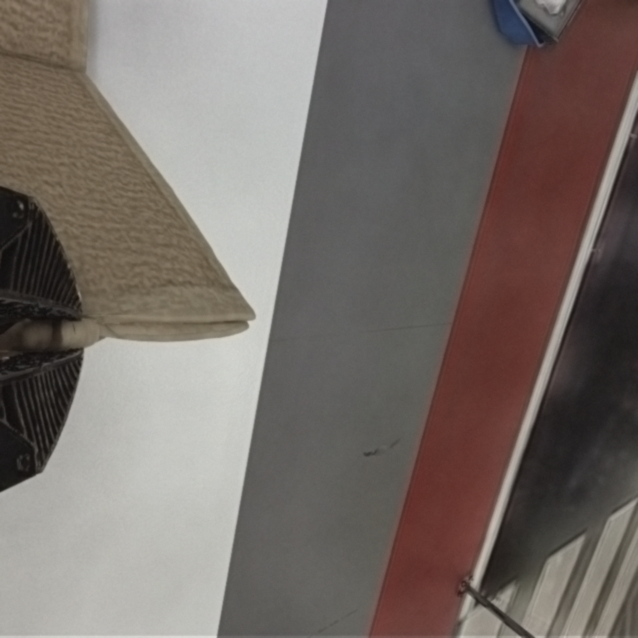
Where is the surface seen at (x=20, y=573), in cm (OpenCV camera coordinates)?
(-23.2, 19.8, 48.1)

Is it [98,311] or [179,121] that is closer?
[98,311]

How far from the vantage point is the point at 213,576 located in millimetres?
631

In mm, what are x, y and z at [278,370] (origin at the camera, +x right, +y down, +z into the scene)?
(-113, 146, 1738)

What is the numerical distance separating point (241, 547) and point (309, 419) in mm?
449

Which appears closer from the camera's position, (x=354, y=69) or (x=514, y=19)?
(x=354, y=69)

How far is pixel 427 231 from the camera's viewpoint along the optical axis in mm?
1957

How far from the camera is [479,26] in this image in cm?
178.0

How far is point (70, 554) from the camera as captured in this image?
50.5 centimetres

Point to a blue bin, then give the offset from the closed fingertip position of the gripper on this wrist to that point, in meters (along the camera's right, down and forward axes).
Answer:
(512, 29), offset (0.648, -0.855, 1.618)

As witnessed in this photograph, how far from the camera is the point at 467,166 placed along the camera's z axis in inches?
77.74

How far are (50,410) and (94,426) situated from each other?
0.333 metres

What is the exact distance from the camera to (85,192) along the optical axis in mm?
265

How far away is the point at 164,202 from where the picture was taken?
0.292 metres

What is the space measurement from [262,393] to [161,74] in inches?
53.80

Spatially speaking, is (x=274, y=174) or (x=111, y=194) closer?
(x=111, y=194)

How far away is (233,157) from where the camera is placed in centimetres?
46.9

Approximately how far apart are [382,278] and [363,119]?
0.493 meters
